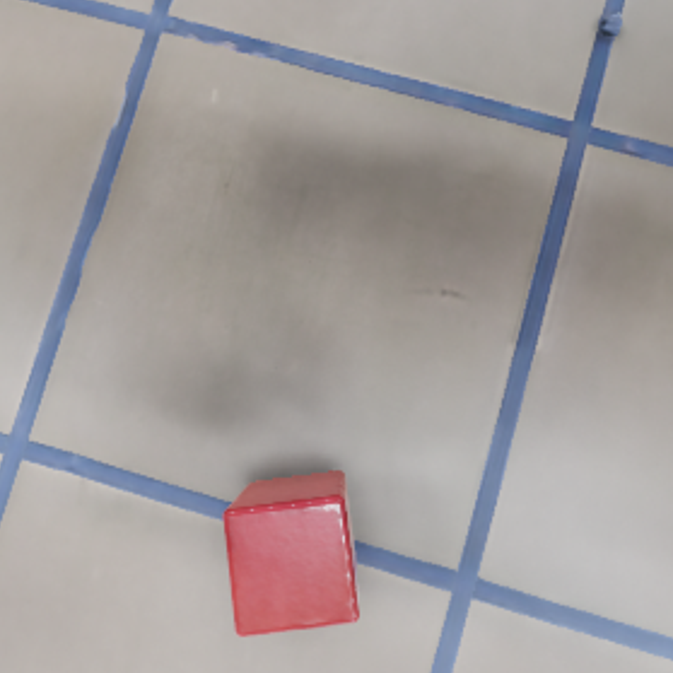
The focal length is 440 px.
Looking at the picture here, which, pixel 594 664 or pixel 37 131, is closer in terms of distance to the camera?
pixel 594 664

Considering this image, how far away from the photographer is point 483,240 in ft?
0.758

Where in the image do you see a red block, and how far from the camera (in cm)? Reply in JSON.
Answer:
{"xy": [271, 519], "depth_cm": 17.2}

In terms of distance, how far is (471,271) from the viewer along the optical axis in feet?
0.754

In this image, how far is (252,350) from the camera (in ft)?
0.750

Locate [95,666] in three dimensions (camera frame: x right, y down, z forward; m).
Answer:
(-0.120, 0.165, 0.217)

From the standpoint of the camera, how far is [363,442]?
0.223 m

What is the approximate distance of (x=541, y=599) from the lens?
21.5cm

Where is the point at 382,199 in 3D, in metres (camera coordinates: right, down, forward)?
(0.024, -0.072, 0.234)

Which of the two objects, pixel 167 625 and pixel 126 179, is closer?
pixel 167 625

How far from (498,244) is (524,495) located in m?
0.129

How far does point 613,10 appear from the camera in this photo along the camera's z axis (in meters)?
0.240

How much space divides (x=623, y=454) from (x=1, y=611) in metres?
0.322

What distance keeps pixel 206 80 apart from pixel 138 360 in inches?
6.13

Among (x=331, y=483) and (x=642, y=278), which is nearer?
(x=331, y=483)

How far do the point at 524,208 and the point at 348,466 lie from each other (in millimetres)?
163

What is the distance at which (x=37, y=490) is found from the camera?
225mm

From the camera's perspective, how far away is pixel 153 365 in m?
0.229
